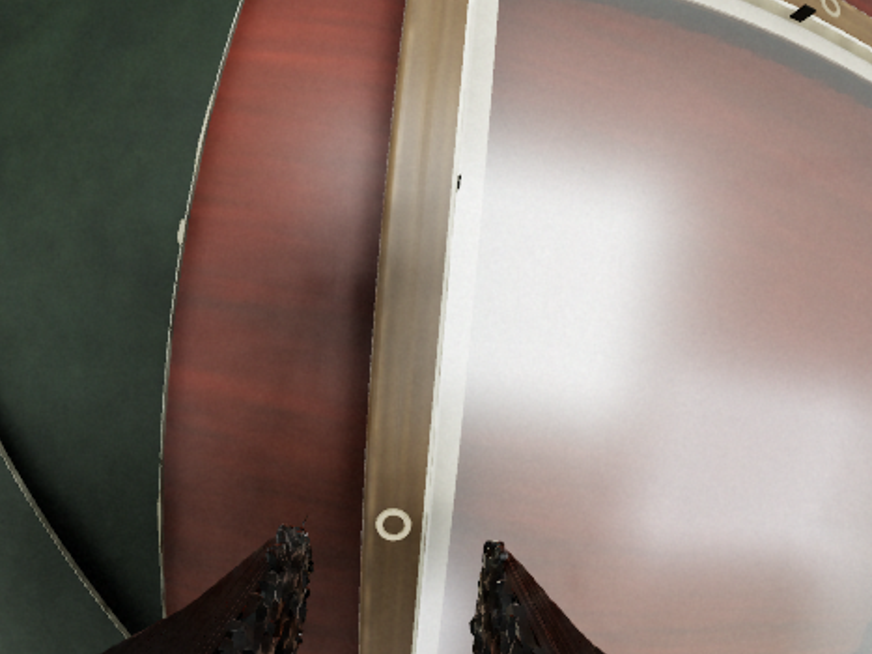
Query: What's the remaining forward stroke to the point at (419, 133)? A rough figure will do.
Result: roughly 4 cm
Query: Report the horizontal and vertical correction that brings the gripper in line with the point at (419, 133). A rough figure will do.
Result: right by 0 cm and up by 7 cm
Query: Determine how far the end effector tips are from the point at (417, 139). A rough figure will do.
Result: roughly 8 cm
